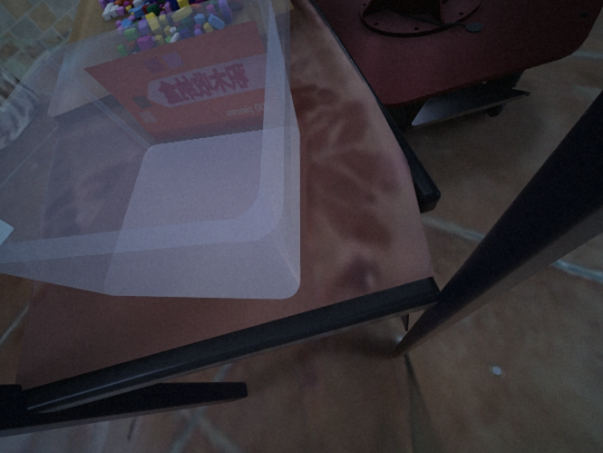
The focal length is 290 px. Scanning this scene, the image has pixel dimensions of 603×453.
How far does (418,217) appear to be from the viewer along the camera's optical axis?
20.8cm

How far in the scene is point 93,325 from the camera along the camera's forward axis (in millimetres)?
209

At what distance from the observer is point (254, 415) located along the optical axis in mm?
583

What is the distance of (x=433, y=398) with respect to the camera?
1.835 ft

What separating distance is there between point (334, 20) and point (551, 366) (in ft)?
2.686

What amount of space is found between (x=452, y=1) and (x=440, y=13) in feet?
0.248

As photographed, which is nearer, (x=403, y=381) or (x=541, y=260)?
(x=541, y=260)

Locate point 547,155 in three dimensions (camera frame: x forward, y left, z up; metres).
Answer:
(0.730, -0.543, 0.162)

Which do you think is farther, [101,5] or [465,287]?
[101,5]

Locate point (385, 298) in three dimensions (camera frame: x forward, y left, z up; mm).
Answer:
(194, -51, -44)

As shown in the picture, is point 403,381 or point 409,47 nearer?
point 403,381

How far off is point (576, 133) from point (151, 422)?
781 millimetres

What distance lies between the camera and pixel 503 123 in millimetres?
785

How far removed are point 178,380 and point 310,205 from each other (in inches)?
23.82

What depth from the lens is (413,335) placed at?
31.5 cm

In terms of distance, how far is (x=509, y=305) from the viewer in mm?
607

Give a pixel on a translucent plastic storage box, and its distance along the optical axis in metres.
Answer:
[209,167], 0.260 metres

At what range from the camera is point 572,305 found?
594 mm
